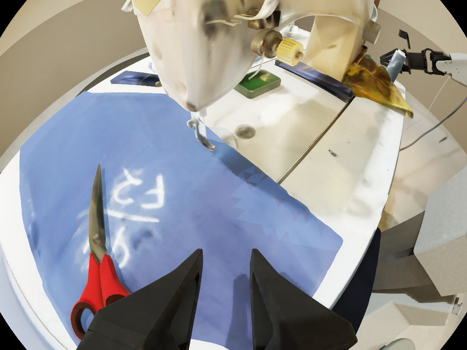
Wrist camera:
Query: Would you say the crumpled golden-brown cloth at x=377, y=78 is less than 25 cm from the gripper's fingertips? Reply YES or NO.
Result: NO
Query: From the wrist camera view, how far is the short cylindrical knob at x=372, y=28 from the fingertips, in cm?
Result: 43.3
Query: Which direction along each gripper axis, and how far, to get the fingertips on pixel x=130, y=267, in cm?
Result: left 9.1, then down 4.3, then forward 1.7
